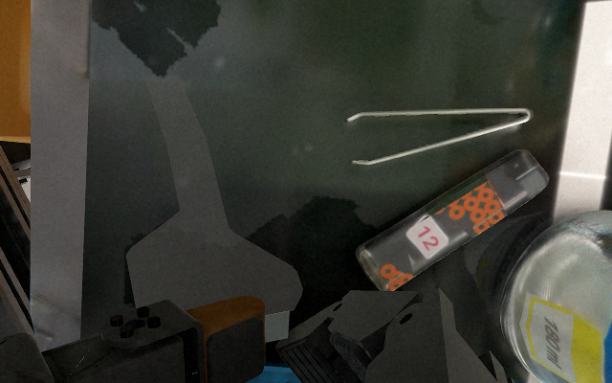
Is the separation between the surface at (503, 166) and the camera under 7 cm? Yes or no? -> no
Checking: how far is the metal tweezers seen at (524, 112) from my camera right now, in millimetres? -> 177 mm
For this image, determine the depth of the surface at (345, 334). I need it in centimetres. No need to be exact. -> 12 cm
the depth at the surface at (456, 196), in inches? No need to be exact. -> 7 in
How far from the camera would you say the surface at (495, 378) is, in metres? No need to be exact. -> 0.10 m
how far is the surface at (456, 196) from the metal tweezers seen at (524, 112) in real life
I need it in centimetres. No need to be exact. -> 4 cm
